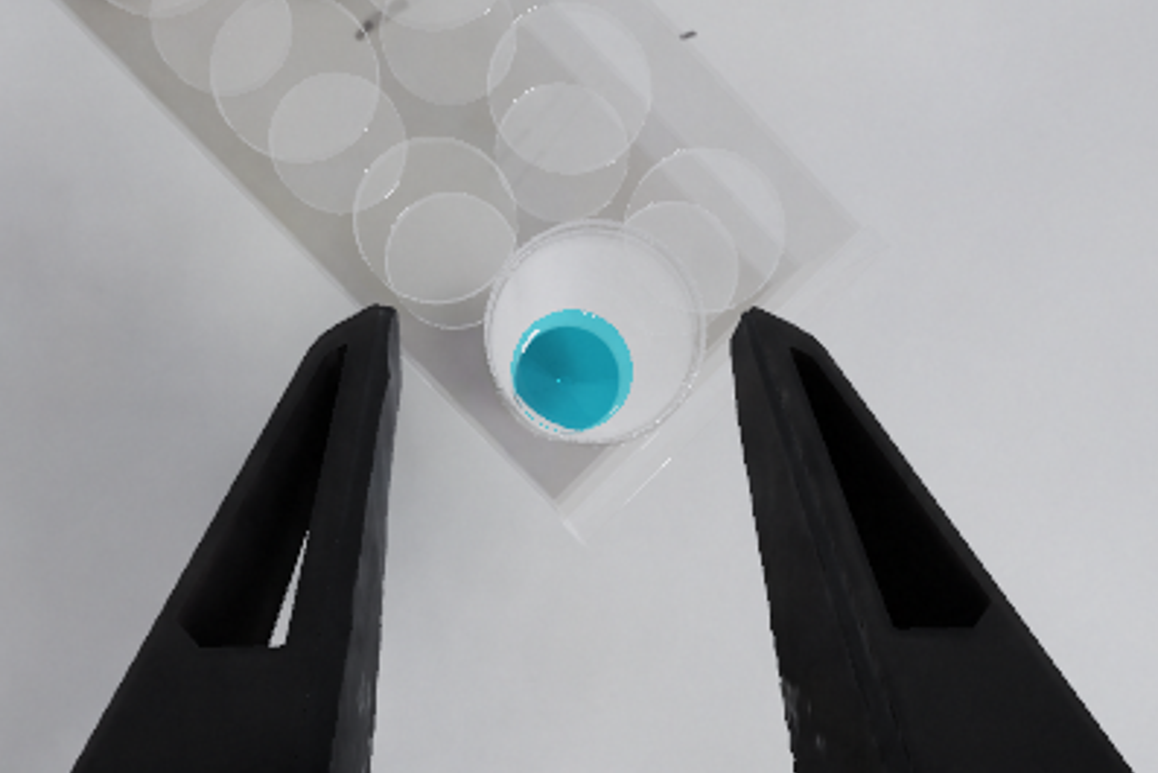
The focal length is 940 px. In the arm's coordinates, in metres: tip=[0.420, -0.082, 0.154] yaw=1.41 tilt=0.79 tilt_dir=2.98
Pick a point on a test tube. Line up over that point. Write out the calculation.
Test tube: at (599, 331)
Spot straight below the gripper: (552, 385)
Offset right in the picture ≈ 0.010 m
Offset up in the picture ≈ 0.011 m
Picture right, in the arm's axes = (cos(yaw), sin(yaw)) = (cos(1.41), sin(1.41)) = (0.160, 0.987)
Picture up, in the arm's axes = (-sin(yaw), cos(yaw)) = (-0.987, 0.160)
Move = offset right * picture right + offset up * picture up = 0.010 * (0.160, 0.987) + 0.011 * (-0.987, 0.160) = (-0.009, 0.012) m
New position = tip + move = (0.420, -0.082) + (-0.009, 0.012) = (0.411, -0.070) m
Length of the move = sqrt((-0.009)^2 + 0.012^2) = 0.015 m
Lined up to begin with (within 0.02 m)? 0.015 < 0.02, so yes
